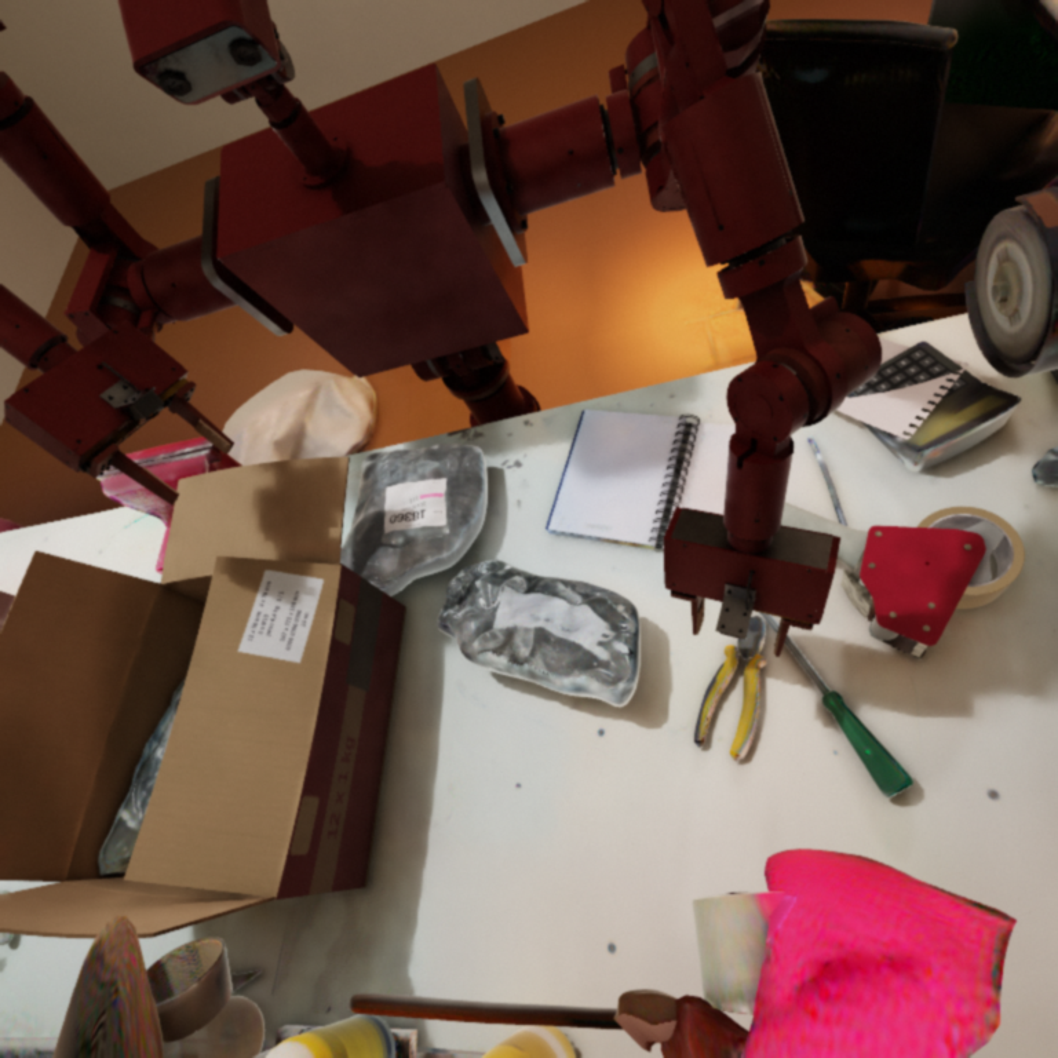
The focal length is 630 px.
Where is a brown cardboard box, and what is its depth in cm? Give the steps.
Location: (87, 712)
Edges: (203, 474), (203, 921)
Apparent span = 921 - 474 = 447 px
True span ~ 52.5 cm
Depth = focal length * true span / apparent span = 630 * 52.5 / 447 = 74.0 cm
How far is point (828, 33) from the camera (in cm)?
98.8
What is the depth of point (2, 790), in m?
0.653
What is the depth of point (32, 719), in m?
0.687
